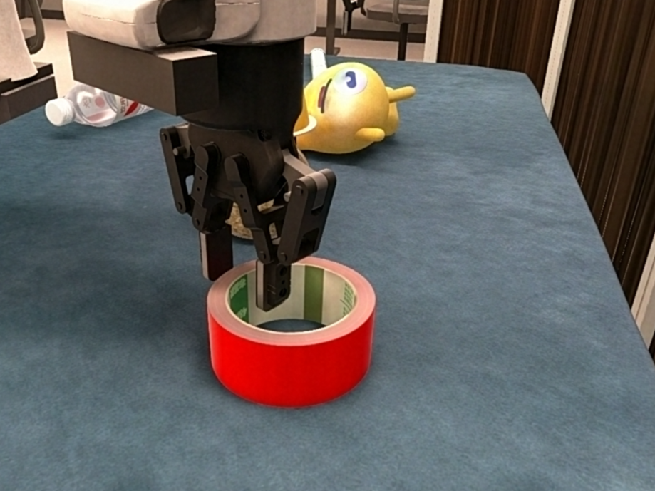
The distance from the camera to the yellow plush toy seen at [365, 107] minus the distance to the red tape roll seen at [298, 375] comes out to 34.1 centimetres.
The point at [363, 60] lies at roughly 128.6 centimetres from the camera.
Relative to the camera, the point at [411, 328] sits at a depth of 44.4 centimetres.
